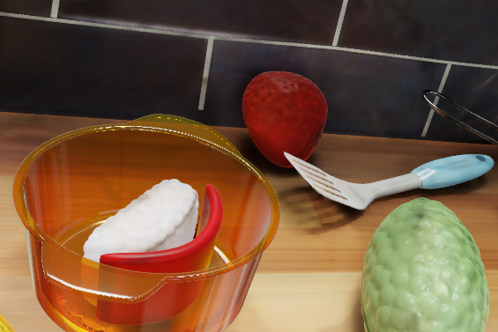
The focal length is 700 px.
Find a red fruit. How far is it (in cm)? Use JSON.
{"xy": [288, 109], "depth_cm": 31.1}
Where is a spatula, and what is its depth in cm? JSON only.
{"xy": [364, 193], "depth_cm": 32.7}
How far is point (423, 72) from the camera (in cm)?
36.2
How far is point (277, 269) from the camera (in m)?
0.276
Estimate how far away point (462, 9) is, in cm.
34.4
